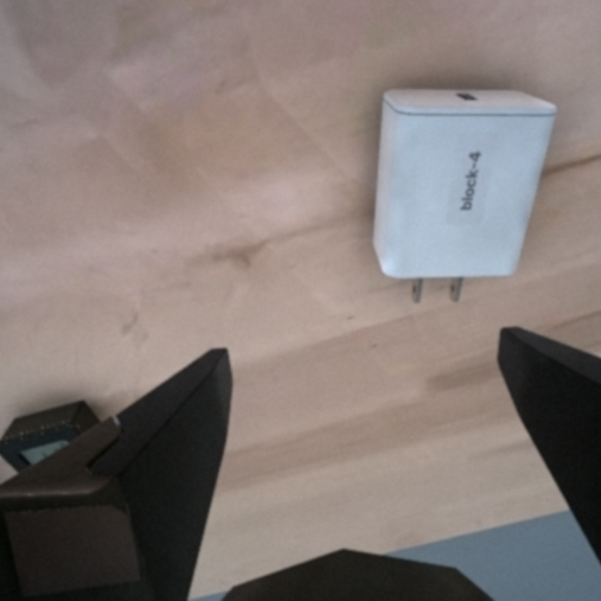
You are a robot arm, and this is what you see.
Work out how much the end effector should move sideways and vertically to point at the white block near [452, 155]. [meters] Roughly is fine. Use signs: + is right and up. -> [+0.02, +0.04]
How far forward must the end effector still travel before its fingertips draw even with the surface at [386, 191] in meters? Roughly is fine. -> 0.03
In a straight line, how far is the surface at [484, 228] from the fingertips in meters? Roughly is fine. -> 0.05
How far does the surface at [454, 206] sit from the gripper fingertips in meters? Roughly is fine. -> 0.05
Please report the up or down distance, in the wrist camera image, between the gripper's pointing line and the surface at [386, 191]. [meters] Roughly is fine. Use signs: + is up. -> +0.03
How far from the camera would you say the white block near [452, 155] is in meters? Roughly is fine. -> 0.12
